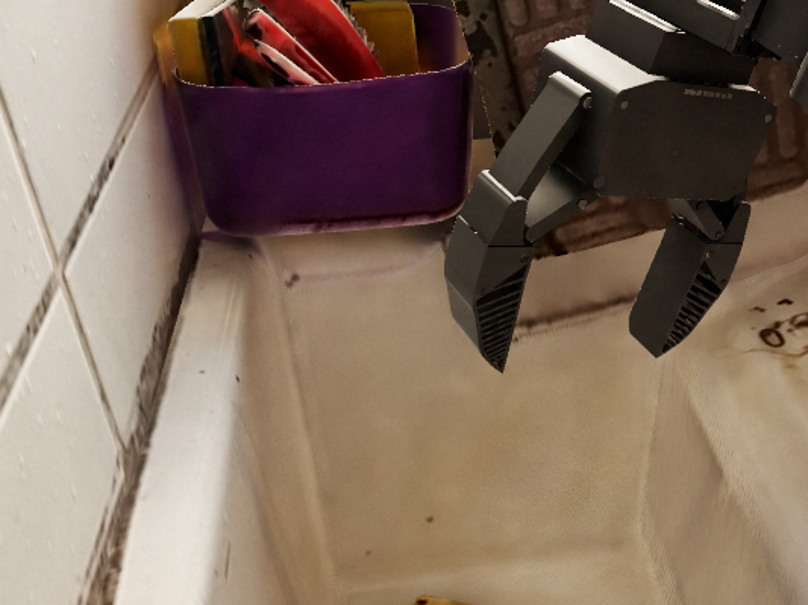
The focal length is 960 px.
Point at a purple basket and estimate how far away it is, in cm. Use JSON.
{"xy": [326, 135], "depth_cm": 51.2}
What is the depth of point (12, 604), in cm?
28.1
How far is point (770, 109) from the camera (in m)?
0.38
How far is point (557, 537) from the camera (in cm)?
72.4
